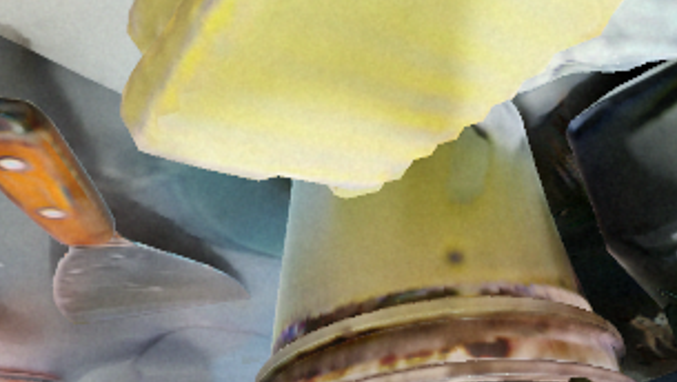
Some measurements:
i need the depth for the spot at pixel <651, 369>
The depth is 56.3 cm.
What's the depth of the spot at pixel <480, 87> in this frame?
About 12.9 cm.
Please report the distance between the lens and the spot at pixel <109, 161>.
Depth: 27.8 cm.
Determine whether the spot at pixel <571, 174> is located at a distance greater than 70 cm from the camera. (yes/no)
No
